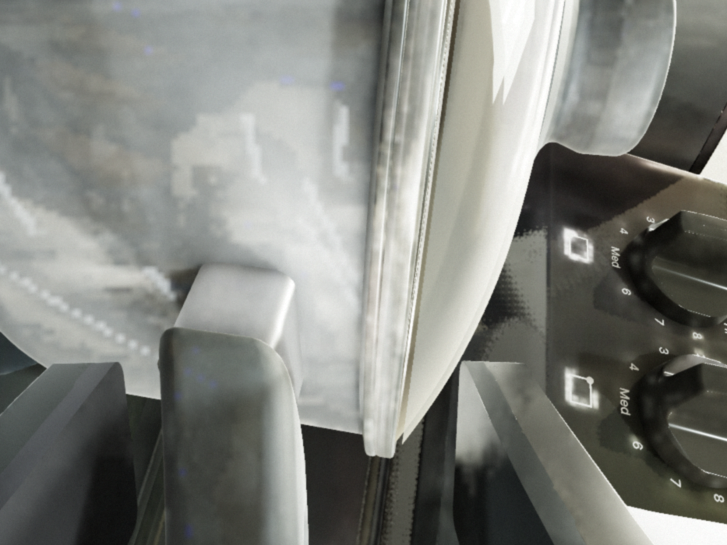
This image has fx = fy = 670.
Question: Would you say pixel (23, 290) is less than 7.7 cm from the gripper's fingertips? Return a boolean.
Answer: True

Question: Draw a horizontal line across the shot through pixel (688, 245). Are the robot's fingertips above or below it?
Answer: Below

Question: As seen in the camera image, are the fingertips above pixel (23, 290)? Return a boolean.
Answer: False

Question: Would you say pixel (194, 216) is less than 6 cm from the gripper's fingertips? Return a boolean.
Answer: True

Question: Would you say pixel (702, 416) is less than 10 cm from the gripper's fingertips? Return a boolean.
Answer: False

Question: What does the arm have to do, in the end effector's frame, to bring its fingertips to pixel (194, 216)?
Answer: Left by 1.4 cm, then up by 2.3 cm, then forward by 2.0 cm

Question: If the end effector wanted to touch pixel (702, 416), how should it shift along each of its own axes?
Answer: Right by 14.7 cm, then down by 7.8 cm, then forward by 15.9 cm

